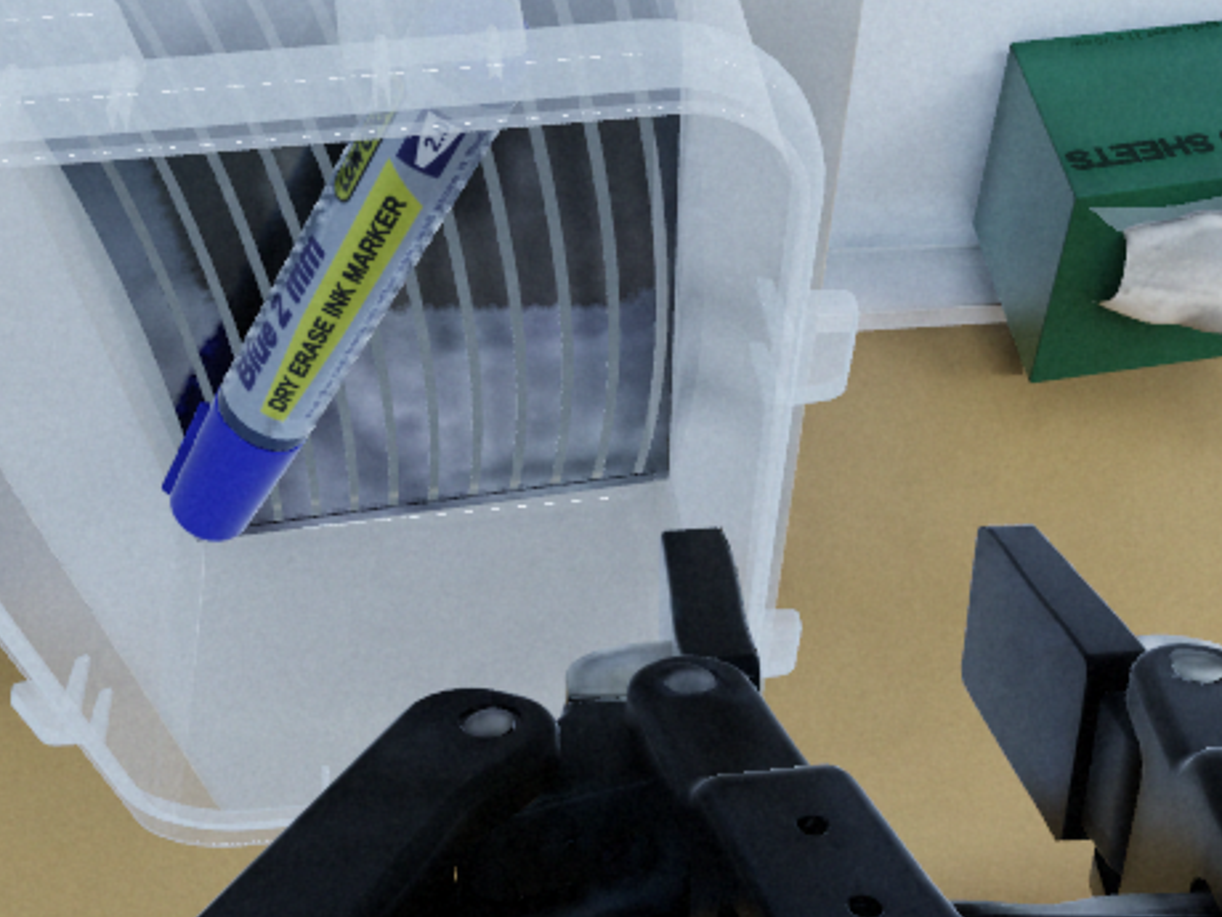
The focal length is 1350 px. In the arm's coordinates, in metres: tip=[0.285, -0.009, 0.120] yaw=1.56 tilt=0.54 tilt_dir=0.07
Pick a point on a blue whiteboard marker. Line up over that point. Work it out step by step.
Blue whiteboard marker: pixel (357, 232)
Where the gripper would land: (792, 407)
Offset right in the picture ≈ -0.060 m
Offset up in the picture ≈ -0.008 m, after correcting for the viewing angle (in raw pixels, the point is above the landing spot)
Picture right, in the arm's axes = (cos(yaw), sin(yaw)) = (cos(1.56), sin(1.56)) = (0.011, 1.000)
Picture up, in the arm's axes = (-sin(yaw), cos(yaw)) = (-1.000, 0.011)
Move = offset right × picture right + offset up × picture up = -0.060 × (0.011, 1.000) + (-0.008) × (-1.000, 0.011) = (0.007, -0.060) m
Target = tip + move = (0.285, -0.009) + (0.007, -0.060) = (0.292, -0.069) m
Length of the move = √(0.007² + (-0.060)²) = 0.060 m
Lined up already (within 0.02 m)? 0.060 ≥ 0.02, so no
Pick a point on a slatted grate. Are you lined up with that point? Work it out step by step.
Slatted grate: pixel (585, 333)
Where the gripper would land: (792, 407)
Offset right in the picture ≈ -0.022 m
Offset up in the picture ≈ -0.051 m, after correcting for the viewing angle (in raw pixels, the point is above the landing spot)
Picture right, in the arm's axes = (cos(yaw), sin(yaw)) = (cos(1.56), sin(1.56)) = (0.011, 1.000)
Picture up, in the arm's axes = (-sin(yaw), cos(yaw)) = (-1.000, 0.011)
Move = offset right × picture right + offset up × picture up = -0.022 × (0.011, 1.000) + (-0.051) × (-1.000, 0.011) = (0.051, -0.023) m
Target = tip + move = (0.285, -0.009) + (0.051, -0.023) = (0.336, -0.032) m
Length of the move = √(0.051² + (-0.023)²) = 0.056 m
Lined up (within 0.02 m)? 0.056 ≥ 0.02, so no
